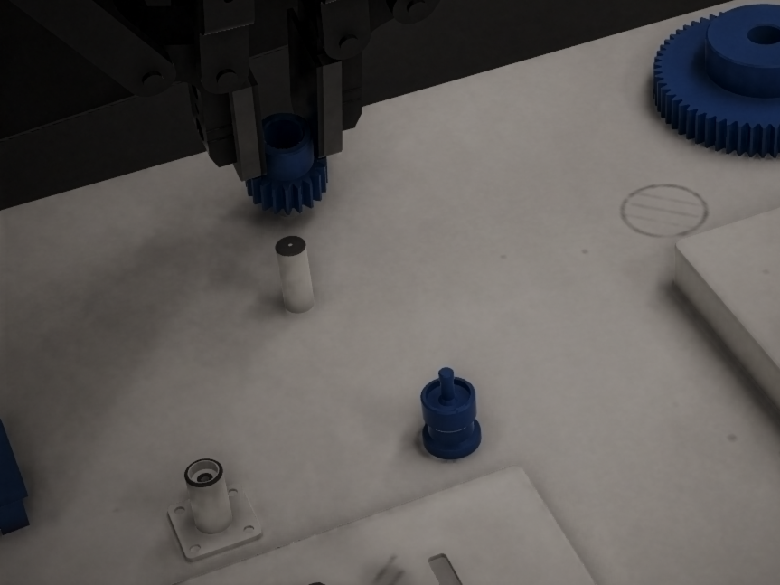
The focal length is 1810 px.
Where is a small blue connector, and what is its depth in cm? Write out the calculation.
Position in the image: (447, 414)
Opposite edges: (423, 416), (477, 410)
Apparent size = √((477 − 423)² + (416 − 410)²) = 54 px
Physical size ≈ 1.2 cm
Distance = focal length × physical size / apparent size = 1810 × 1.2 / 54 = 40.2 cm
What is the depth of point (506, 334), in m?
0.45
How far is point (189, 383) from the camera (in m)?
0.44
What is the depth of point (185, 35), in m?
0.43
